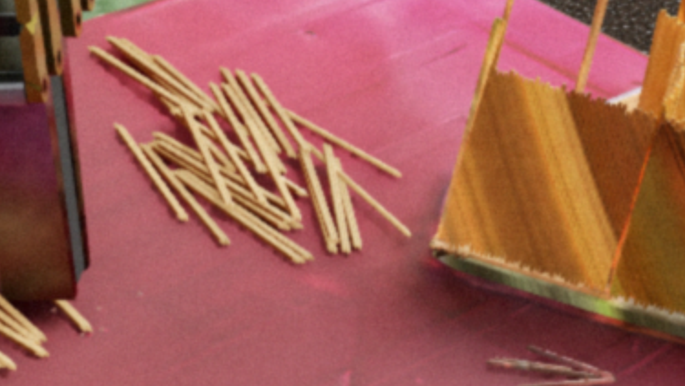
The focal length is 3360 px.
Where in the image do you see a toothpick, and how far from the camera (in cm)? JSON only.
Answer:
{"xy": [243, 172], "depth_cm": 106.1}

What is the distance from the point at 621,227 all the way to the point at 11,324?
19.7cm

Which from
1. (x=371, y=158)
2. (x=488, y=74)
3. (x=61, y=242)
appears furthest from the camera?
(x=371, y=158)

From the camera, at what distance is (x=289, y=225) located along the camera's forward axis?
3.441 feet

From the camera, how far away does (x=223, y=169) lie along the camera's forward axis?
3.508 feet

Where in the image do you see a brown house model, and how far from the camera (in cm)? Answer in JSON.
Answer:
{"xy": [634, 209], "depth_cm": 102.9}

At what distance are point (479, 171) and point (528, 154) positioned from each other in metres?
0.02

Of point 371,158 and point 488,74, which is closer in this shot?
point 488,74

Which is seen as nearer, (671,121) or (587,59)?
(671,121)

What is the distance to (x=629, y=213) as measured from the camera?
40.85 inches

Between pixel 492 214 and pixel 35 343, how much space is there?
0.16 m

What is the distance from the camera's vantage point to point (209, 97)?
110.6 centimetres

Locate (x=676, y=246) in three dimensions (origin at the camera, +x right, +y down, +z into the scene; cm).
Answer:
(10.2, 1.6, 103.2)

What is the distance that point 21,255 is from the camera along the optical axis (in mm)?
963

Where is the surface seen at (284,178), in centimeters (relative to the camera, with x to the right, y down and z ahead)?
(-1.9, -0.5, 107.1)

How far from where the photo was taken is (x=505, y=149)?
103.1 centimetres

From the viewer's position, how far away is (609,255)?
1.04m

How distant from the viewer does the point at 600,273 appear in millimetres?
1041
